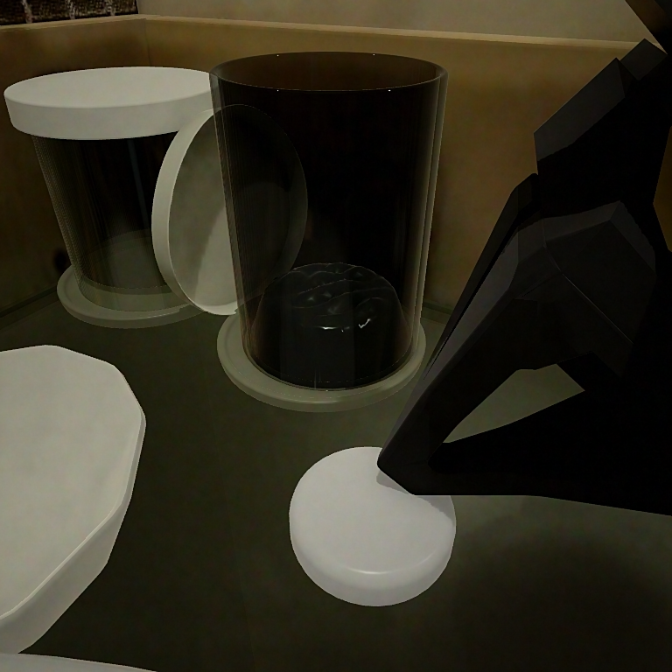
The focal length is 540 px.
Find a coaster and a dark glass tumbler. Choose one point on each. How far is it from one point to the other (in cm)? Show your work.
Coaster: pixel (241, 367), depth ≈ 20.4 cm
Dark glass tumbler: pixel (358, 174), depth ≈ 14.8 cm
Difference in the image plane ≈ 7.0 cm
Depth difference = 20.4 - 14.8 = 5.6 cm
Distance = sqrt(difference in the image plane^2 + depth difference^2) = sqrt(7.0^2 + 5.6^2) = 9.0 cm
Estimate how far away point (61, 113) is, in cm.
18.3
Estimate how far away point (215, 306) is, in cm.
23.2
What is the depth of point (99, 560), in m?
0.116
